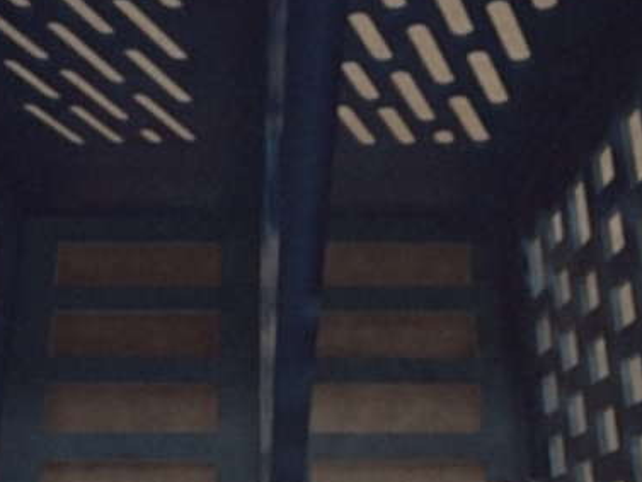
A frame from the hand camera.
Point (583, 249): more than 30 cm from the lens or not? Answer: no
Point (338, 140): more than 60 cm from the lens or not? Answer: no
Point (390, 80): more than 40 cm from the lens or not? Answer: no
